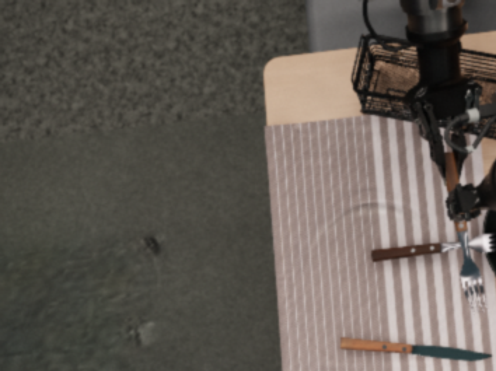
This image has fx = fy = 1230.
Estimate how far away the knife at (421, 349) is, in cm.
165.6
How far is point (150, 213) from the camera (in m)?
2.375
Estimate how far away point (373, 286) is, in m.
1.690
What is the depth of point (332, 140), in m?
1.731
